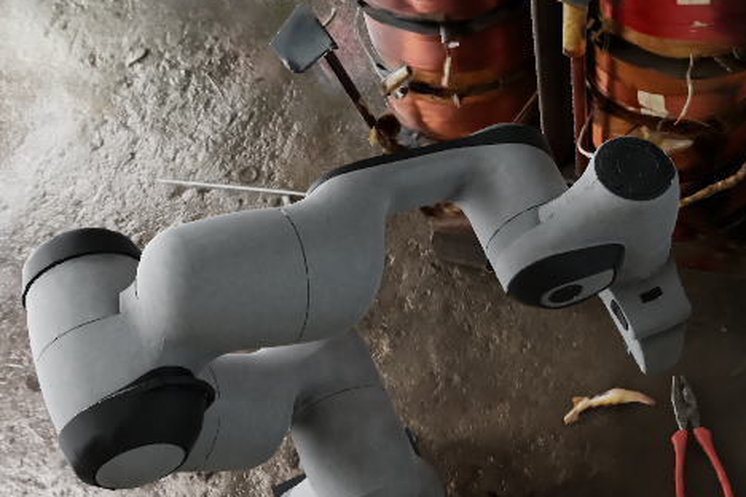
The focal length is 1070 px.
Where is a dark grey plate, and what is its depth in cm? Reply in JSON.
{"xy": [300, 45], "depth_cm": 108.5}
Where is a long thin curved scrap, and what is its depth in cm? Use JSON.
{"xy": [609, 399], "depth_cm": 144.3}
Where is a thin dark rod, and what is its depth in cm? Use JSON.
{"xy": [384, 145], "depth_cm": 133.3}
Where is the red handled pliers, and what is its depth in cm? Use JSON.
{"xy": [681, 418], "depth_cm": 141.2}
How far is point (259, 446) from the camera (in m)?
0.982
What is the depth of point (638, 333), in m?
1.015
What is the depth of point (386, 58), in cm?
124.6
